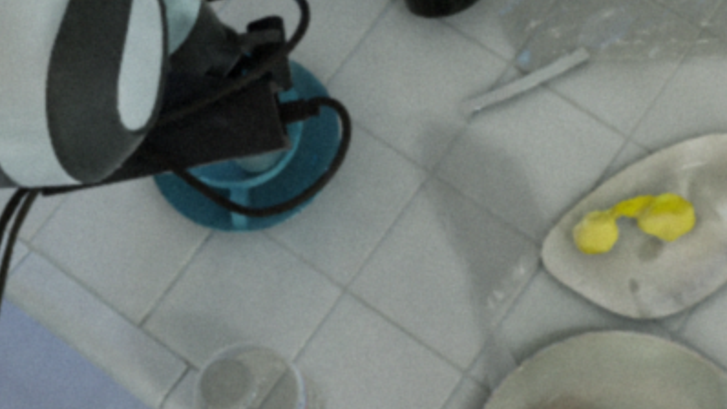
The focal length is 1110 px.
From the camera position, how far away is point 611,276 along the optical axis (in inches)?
32.62

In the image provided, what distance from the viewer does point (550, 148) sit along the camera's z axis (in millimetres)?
863

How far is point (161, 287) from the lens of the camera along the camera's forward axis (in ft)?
2.84

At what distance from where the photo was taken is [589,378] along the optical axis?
804mm

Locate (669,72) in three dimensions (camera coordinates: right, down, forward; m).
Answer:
(0.244, -0.106, 0.870)

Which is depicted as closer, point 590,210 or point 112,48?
point 112,48

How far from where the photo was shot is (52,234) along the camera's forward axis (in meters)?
0.89

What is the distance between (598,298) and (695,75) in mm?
202

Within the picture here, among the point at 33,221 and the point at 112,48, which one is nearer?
the point at 112,48

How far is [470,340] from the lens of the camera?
0.83 metres

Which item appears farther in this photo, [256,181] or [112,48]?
[256,181]

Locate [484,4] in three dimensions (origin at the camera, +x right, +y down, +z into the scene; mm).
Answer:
(99, -163, 902)

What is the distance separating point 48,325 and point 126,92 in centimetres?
42.2

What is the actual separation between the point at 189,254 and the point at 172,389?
10.3 centimetres

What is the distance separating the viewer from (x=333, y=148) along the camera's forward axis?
0.84 meters

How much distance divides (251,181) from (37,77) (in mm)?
359

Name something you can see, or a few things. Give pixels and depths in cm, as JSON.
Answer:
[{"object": "clear plastic bag", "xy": [663, 6], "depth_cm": 87.5}]

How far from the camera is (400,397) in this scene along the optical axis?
0.82m
